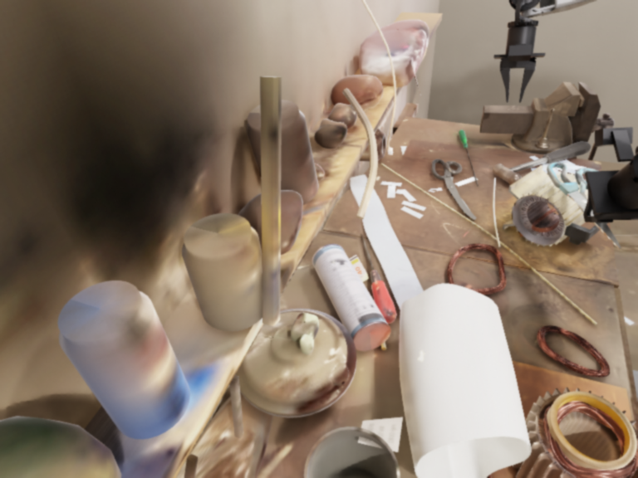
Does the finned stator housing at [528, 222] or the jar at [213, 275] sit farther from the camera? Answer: The finned stator housing.
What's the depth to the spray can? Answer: Around 778 mm.
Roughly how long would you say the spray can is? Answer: Around 214 mm.
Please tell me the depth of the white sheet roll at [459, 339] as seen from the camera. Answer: Around 595 mm.
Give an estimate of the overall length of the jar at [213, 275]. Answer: Around 128 mm.
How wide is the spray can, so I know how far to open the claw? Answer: Around 65 mm.
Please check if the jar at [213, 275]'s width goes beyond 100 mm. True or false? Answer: False.
